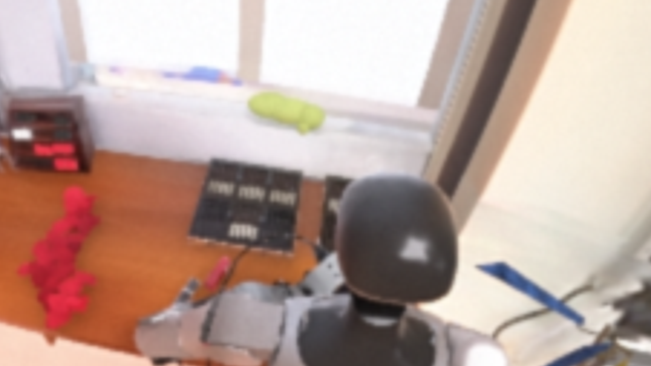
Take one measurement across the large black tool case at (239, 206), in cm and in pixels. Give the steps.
Physical size ≈ 22.4 cm
Edges: (199, 200), (298, 216)
Apparent size = √((298 − 199)² + (216 − 200)²) = 100 px
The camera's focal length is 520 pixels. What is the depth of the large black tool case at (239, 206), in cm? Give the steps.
Depth = focal length × physical size / apparent size = 520 × 22.4 / 100 = 116.5 cm
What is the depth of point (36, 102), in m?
1.094
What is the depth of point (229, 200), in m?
1.141
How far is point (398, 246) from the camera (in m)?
0.391
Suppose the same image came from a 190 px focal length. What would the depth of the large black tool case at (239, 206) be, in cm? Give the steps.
Depth = focal length × physical size / apparent size = 190 × 22.4 / 100 = 42.6 cm
